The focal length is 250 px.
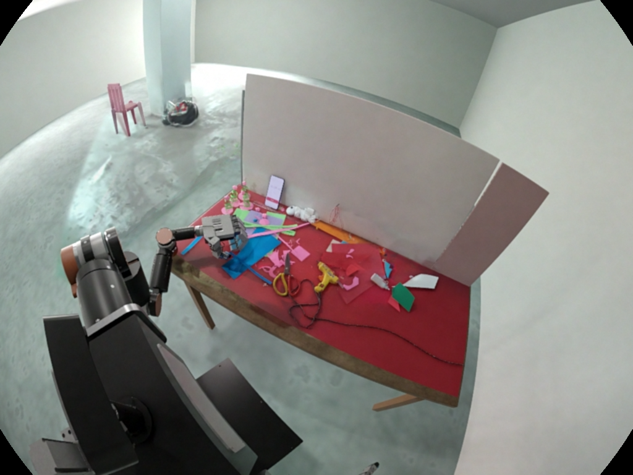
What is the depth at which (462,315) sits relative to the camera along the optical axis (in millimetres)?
963

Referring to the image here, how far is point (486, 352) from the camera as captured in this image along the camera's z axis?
147.3cm

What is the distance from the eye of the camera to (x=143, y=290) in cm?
65.3

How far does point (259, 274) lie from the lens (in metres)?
0.955

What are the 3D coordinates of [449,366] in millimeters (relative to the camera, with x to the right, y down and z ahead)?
(510, 494, 798)

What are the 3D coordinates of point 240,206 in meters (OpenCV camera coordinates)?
(-0.372, -0.152, 1.198)

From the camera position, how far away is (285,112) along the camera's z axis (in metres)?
0.937

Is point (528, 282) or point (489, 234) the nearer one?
point (489, 234)

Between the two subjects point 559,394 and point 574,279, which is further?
point 574,279

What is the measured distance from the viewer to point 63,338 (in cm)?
13.2

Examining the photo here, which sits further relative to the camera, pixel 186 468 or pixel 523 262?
pixel 523 262

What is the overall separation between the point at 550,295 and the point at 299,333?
149.2 cm

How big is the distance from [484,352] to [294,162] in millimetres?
1872

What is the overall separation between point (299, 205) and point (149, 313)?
812mm

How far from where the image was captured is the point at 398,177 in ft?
3.023

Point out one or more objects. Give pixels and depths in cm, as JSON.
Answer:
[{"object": "red sheet", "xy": [371, 260], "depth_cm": 109.0}, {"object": "scissors", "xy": [287, 266], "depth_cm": 99.9}, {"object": "white sheet", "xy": [432, 279], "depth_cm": 105.4}, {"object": "green sheet", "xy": [403, 294], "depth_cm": 95.7}]

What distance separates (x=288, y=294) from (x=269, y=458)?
2.395ft

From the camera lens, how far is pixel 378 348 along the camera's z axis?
0.828m
